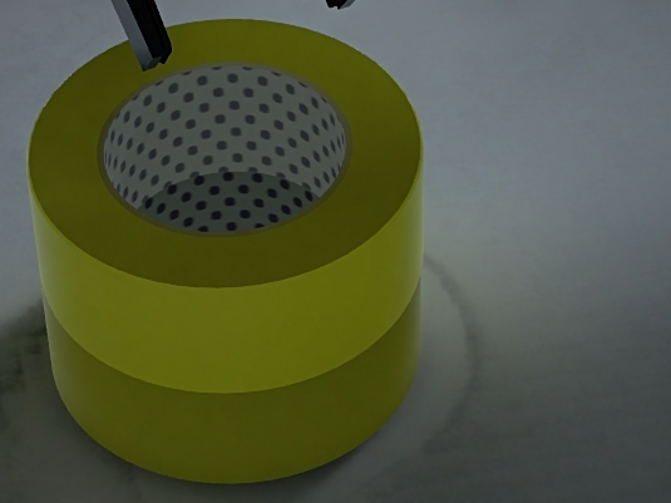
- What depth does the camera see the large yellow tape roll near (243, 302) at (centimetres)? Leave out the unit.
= 85.6
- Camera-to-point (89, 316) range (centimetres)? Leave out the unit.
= 88.3
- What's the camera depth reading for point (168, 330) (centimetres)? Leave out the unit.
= 86.7
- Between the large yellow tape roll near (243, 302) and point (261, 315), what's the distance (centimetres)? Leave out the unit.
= 0.8
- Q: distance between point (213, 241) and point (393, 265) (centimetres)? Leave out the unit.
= 5.8
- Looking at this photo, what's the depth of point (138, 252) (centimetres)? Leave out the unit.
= 86.3
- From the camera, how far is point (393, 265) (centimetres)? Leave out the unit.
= 88.4
